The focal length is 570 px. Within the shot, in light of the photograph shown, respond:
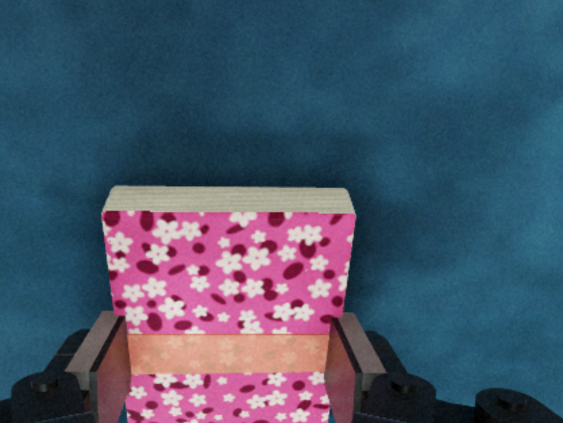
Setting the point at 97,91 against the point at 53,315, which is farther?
the point at 53,315

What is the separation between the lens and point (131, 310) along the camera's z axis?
0.142 metres

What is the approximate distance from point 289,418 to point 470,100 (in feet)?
0.331

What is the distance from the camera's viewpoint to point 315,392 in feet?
0.529

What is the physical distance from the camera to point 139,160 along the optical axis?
0.450 feet

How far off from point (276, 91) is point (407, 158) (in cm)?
3.7

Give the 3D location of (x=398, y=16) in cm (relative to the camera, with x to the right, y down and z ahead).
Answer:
(2.5, -4.2, 12.4)

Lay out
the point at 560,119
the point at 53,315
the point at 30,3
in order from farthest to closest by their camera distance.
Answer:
the point at 53,315
the point at 560,119
the point at 30,3

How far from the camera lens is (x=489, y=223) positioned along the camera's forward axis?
0.502ft

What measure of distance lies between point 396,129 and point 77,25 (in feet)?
0.251

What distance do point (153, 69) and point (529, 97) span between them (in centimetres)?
8.8

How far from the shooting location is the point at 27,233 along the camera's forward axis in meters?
0.146

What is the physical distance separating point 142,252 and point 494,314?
0.341ft

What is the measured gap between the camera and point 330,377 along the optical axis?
14.8 cm

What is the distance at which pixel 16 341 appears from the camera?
0.539ft

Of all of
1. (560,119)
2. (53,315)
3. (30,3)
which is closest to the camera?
(30,3)

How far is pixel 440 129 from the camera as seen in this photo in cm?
13.8

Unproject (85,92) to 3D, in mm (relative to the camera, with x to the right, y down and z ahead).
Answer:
(-45, -27, 128)

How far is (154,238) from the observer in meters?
0.132

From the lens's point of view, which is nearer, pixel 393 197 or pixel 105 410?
pixel 105 410

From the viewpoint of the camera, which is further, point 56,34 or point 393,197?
point 393,197

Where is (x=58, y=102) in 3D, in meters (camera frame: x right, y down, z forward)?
(-0.052, -0.025, 0.128)
